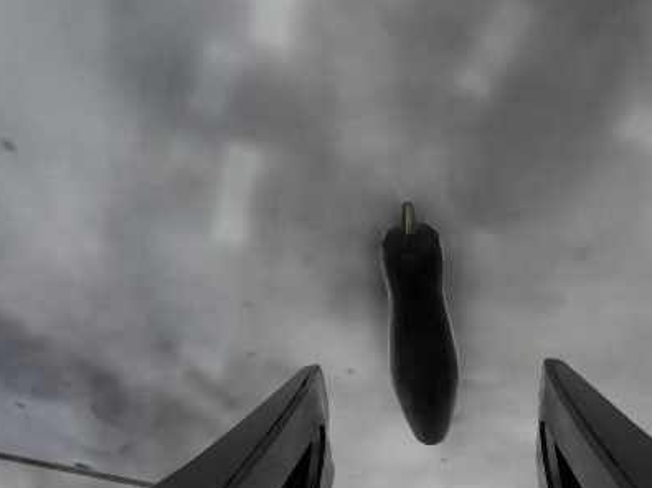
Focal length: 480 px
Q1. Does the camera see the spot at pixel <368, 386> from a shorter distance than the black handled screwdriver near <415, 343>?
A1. no

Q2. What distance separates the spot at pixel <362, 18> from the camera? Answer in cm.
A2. Its depth is about 11.1 centimeters.

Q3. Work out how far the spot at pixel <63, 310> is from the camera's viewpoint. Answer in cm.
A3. About 18.9 centimeters.

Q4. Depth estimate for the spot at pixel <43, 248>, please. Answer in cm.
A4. Roughly 17.3 centimeters from the viewpoint.

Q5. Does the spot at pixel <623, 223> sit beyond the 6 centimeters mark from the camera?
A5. yes

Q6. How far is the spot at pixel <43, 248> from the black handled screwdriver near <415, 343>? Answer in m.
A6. It's about 0.118 meters.

